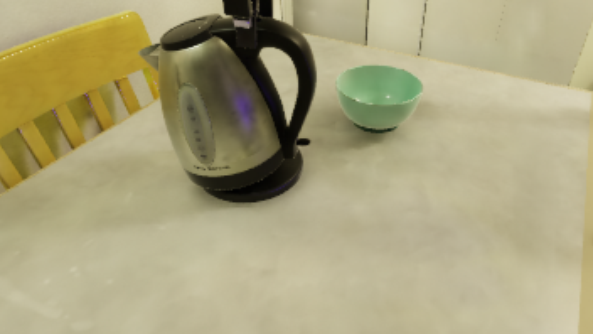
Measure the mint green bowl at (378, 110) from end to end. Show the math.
True span ≈ 13.3 cm
Endpoints: (339, 98), (420, 98)
Apparent span = 420 - 339 = 81 px
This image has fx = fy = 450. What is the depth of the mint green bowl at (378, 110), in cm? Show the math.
Depth = focal length * true span / apparent span = 450 * 13.3 / 81 = 73.9 cm
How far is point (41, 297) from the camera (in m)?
0.499
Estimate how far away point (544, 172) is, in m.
0.693
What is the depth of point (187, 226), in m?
0.589
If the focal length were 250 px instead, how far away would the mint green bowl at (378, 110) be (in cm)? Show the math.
Depth = focal length * true span / apparent span = 250 * 13.3 / 81 = 41.0 cm
